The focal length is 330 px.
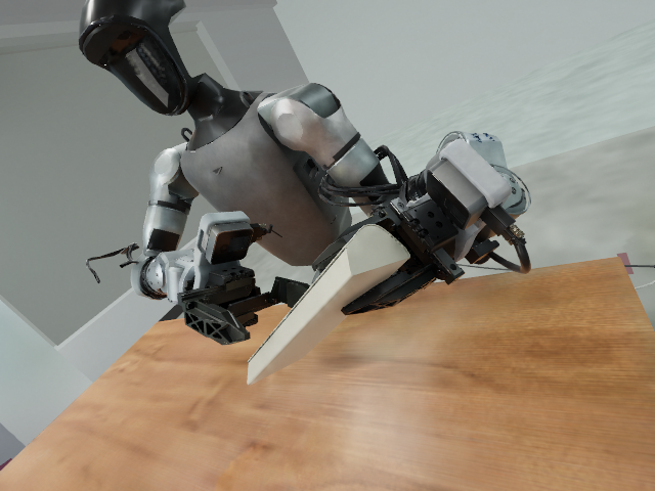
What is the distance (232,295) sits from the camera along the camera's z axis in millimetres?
330

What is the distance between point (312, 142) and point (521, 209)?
250 millimetres

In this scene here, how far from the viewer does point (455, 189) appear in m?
0.203

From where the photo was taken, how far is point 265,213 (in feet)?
1.699

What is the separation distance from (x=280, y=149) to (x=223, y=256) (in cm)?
19.0

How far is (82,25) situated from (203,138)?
0.173 m

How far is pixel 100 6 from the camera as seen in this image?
35.3cm

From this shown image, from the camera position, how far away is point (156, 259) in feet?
1.491

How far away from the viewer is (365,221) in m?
0.263

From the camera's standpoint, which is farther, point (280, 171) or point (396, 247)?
point (280, 171)

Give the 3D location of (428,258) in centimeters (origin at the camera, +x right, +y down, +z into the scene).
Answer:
(7.7, 1.0, 24.9)

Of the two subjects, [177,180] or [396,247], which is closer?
[396,247]

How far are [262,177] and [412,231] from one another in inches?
11.14

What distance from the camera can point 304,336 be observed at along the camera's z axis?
242 millimetres

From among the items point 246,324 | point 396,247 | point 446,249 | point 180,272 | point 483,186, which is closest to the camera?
point 483,186

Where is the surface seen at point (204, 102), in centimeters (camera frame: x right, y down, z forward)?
(-17.3, -20.0, 46.0)

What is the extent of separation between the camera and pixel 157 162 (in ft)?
1.859
